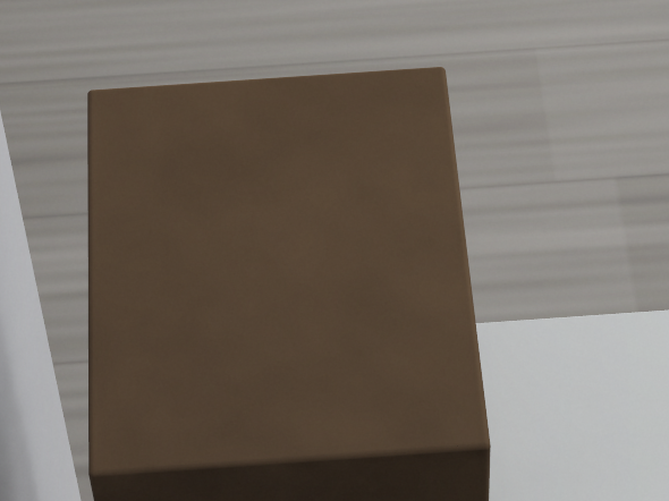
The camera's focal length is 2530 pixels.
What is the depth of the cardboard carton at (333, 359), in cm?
129.1
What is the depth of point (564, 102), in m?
2.693
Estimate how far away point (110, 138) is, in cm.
138.3
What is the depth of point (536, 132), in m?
2.669
